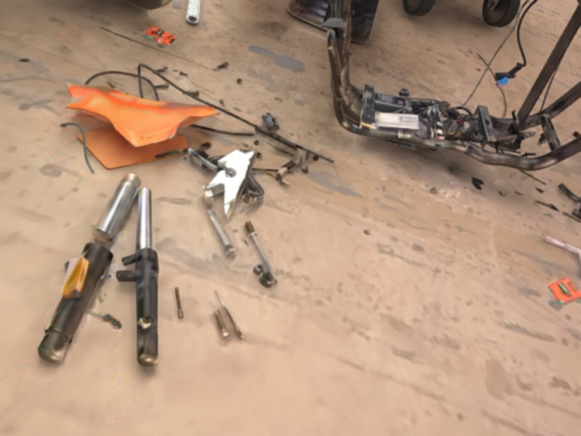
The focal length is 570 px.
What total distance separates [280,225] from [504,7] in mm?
1355

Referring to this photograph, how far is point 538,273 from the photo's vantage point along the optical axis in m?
1.292

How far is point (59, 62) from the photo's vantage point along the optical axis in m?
1.286

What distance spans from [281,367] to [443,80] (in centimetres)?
113.5

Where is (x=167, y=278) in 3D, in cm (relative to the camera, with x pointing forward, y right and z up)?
(100.4, -21.9, -10.7)

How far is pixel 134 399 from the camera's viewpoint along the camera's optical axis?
853mm

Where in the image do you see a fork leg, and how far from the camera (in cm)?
(67, 313), 87.0 cm

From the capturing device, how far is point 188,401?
874 mm

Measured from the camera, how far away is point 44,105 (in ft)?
3.893

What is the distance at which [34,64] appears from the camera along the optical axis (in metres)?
1.257

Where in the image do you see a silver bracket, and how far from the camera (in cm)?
(236,161), 119.0 cm

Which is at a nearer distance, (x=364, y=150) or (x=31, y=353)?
(x=31, y=353)

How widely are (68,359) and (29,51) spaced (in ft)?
2.521

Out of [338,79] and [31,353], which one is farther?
[338,79]

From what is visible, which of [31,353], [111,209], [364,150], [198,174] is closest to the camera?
[31,353]

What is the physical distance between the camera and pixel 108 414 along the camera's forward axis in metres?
0.828

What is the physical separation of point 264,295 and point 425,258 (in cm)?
38.7

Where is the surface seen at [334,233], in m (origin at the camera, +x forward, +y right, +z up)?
(1.189, 0.093, -0.033)

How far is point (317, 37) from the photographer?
167.9 cm
